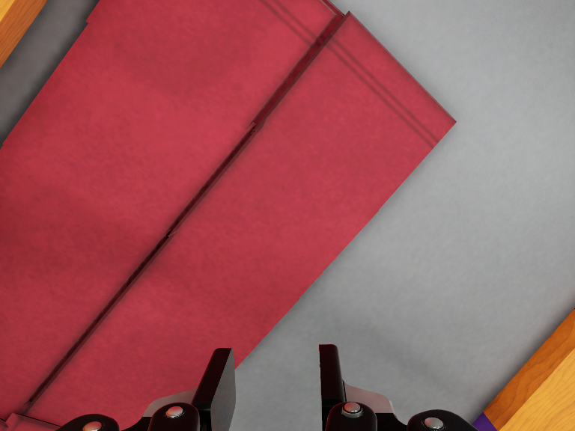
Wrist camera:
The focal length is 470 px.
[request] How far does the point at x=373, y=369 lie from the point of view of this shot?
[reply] It's about 32.3 centimetres away.
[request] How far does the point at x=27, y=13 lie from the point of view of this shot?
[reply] It's about 19.5 centimetres away.
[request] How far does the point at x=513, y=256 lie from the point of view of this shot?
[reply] It's about 31.1 centimetres away.
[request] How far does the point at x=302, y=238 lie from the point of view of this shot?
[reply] It's about 26.5 centimetres away.
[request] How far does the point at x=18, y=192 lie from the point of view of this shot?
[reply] It's about 22.6 centimetres away.
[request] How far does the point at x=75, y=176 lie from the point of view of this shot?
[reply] It's about 22.9 centimetres away.
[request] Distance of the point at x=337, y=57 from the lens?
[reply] Its depth is about 23.2 centimetres.
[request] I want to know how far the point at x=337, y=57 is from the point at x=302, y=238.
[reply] I get 9.8 centimetres.
